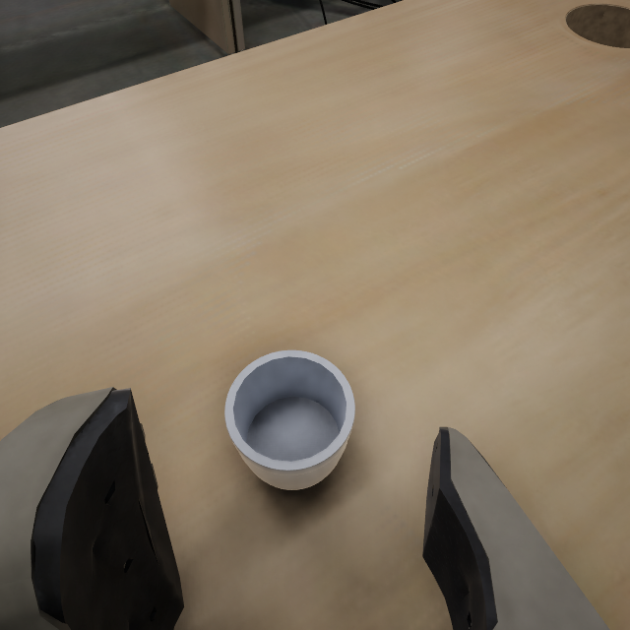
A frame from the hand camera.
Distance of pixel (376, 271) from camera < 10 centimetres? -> no
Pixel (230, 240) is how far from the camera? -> 17.3 centimetres
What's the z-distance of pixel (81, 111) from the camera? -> 21.8 centimetres
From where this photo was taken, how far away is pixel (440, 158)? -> 19.9 centimetres
